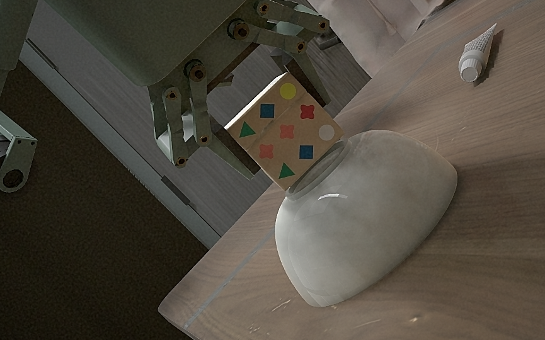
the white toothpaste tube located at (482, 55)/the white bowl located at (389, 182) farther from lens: the white toothpaste tube
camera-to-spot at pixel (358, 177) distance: 373 millimetres
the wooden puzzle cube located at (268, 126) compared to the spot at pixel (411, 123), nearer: the wooden puzzle cube located at (268, 126)
